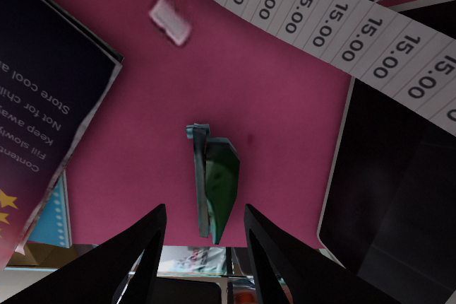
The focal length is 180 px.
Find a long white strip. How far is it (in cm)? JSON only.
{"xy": [315, 16], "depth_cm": 7.0}
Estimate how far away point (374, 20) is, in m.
0.065
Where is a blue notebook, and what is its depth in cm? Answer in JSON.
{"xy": [58, 225], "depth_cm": 15.3}
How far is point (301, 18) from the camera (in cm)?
7.2
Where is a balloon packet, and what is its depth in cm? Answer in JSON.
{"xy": [49, 1], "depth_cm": 8.6}
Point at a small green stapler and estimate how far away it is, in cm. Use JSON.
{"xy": [223, 172], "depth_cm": 11.4}
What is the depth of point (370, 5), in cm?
6.4
